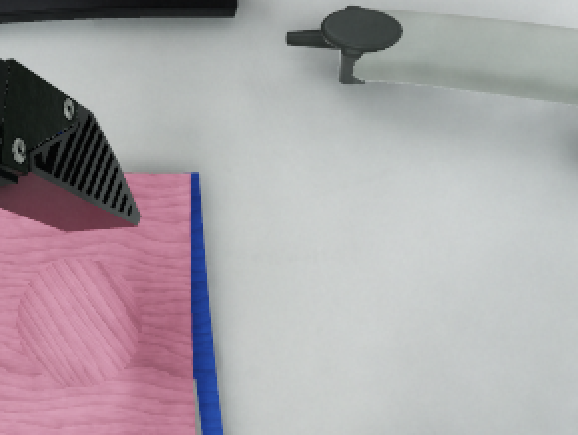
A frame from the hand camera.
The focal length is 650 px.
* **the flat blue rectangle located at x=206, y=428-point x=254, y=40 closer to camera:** The flat blue rectangle located at x=206, y=428
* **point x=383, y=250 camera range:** 0.28 meters
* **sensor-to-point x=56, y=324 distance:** 0.23 meters
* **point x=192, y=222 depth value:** 0.26 meters
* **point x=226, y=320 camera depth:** 0.26 meters
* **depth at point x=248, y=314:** 0.26 meters
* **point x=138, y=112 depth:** 0.27 meters
